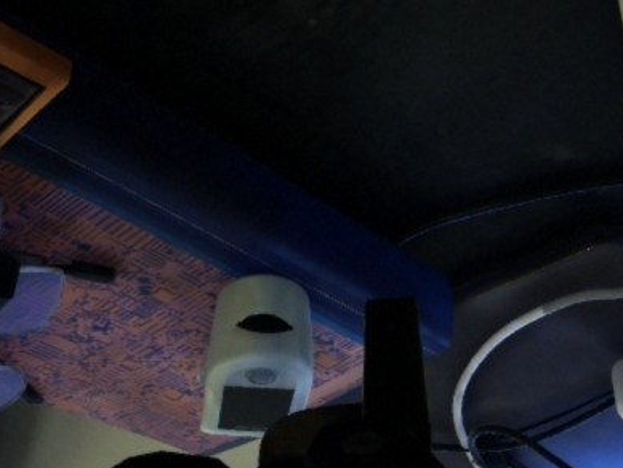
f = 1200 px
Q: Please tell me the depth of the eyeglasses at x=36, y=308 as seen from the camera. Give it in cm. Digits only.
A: 40.7
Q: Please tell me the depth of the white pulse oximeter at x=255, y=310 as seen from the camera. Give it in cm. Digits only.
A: 40.3
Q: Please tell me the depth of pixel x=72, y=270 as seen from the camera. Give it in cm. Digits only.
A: 40.5
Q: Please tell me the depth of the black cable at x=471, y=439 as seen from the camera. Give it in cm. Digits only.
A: 55.8
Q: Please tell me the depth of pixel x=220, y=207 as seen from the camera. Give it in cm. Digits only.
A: 39.2
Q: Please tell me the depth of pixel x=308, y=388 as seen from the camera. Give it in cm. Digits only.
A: 41.0
